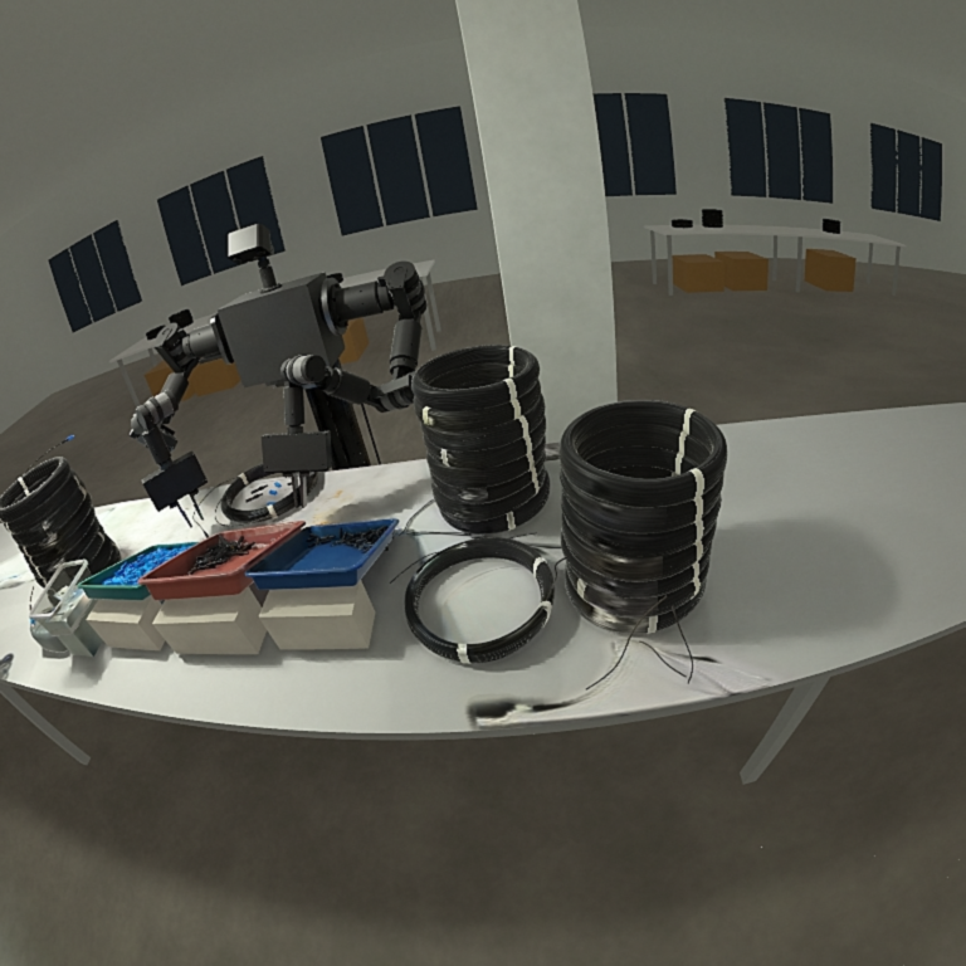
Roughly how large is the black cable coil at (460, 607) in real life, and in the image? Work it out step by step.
Physical span ≈ 26.4 cm
Edge pixels: (411, 629), (550, 569)
Span in pixels = √((550 − 411)² + (629 − 569)²) = 151 px
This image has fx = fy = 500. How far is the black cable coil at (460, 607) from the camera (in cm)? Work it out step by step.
Depth = focal length × physical span / span in pixels = 500 × 26.4 / 151 = 87.4 cm
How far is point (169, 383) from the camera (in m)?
1.283
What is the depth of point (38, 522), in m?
0.851
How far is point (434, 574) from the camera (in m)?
0.949
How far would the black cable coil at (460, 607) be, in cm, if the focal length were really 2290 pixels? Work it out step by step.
Depth = focal length × physical span / span in pixels = 2290 × 26.4 / 151 = 400.4 cm
